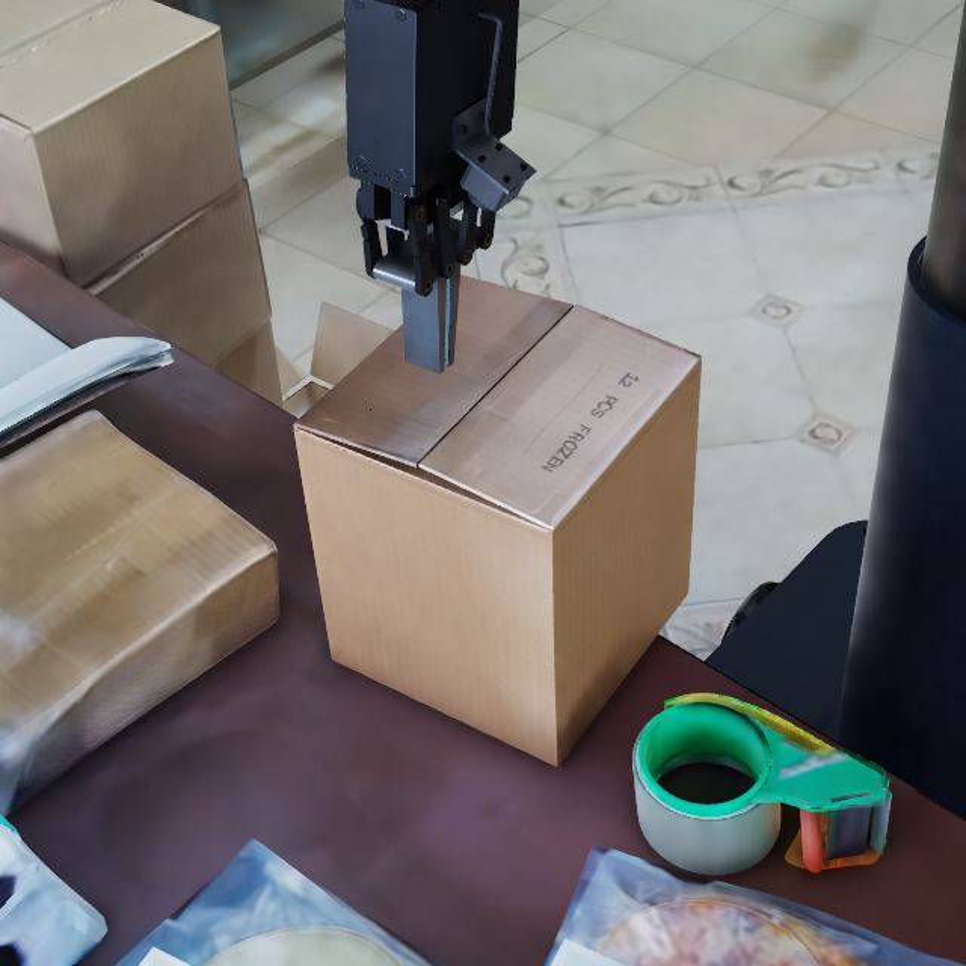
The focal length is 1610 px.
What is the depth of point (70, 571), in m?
1.026
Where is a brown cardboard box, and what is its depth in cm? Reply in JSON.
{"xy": [491, 473], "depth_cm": 86.8}
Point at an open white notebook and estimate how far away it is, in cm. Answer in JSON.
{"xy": [47, 384], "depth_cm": 113.3}
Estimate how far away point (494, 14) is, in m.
0.777
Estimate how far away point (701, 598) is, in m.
2.086
